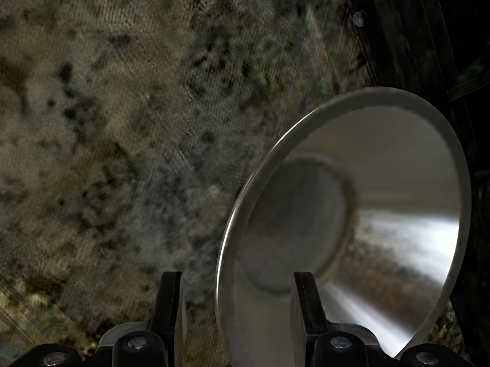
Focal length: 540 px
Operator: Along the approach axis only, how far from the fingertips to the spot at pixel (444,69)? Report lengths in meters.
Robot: 0.116 meters.
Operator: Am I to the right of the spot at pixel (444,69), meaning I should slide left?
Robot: No.
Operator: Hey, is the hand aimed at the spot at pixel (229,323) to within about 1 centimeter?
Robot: No.
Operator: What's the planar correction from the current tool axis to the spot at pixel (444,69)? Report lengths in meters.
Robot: Right by 0.103 meters, up by 0.061 meters.
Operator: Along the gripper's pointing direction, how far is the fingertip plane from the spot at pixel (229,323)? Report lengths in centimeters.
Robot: 1.9 centimeters.
